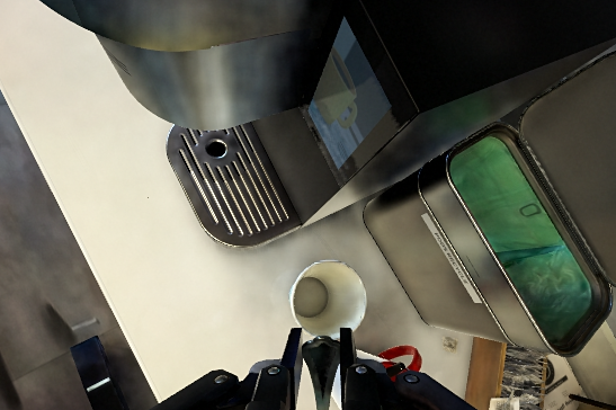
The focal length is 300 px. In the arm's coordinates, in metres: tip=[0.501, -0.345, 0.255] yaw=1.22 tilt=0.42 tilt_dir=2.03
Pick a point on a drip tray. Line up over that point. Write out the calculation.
Drip tray: pixel (211, 179)
Spot straight below the gripper: (272, 307)
Gap right in the image ≈ -0.090 m
Gap up in the image ≈ 0.167 m
Image right, in the arm's axes = (cos(yaw), sin(yaw)) = (cos(1.22), sin(1.22)) = (0.344, 0.939)
Image up, in the arm's axes = (-sin(yaw), cos(yaw)) = (-0.939, 0.344)
Move = gap right × image right + gap up × image up = -0.090 × (0.344, 0.939) + 0.167 × (-0.939, 0.344) = (-0.188, -0.027) m
Goal = tip + move = (0.501, -0.345) + (-0.188, -0.027) = (0.313, -0.372) m
Length of the move = √((-0.188)² + (-0.027)²) = 0.190 m
Lined up before moving (within 0.02 m)? 0.190 ≥ 0.02, so no
